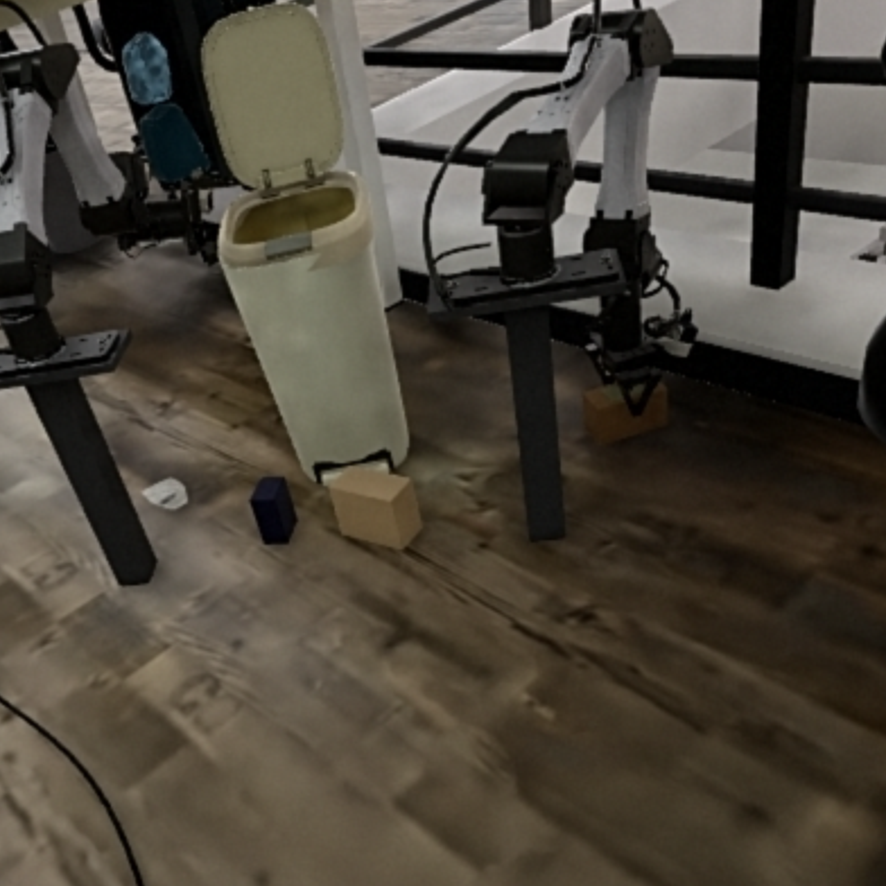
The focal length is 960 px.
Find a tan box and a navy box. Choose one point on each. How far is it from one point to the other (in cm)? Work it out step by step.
Tan box: at (376, 500), depth ≈ 135.9 cm
Navy box: at (274, 518), depth ≈ 144.0 cm
Gap across the image ≈ 15.1 cm
Depth gap = 144.0 - 135.9 = 8.1 cm
Total distance = √(gap across the image² + depth gap²) = √(15.1² + 8.1²) = 17.1 cm
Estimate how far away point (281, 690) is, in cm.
123.6
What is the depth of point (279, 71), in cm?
142.0
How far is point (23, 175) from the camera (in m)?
1.185
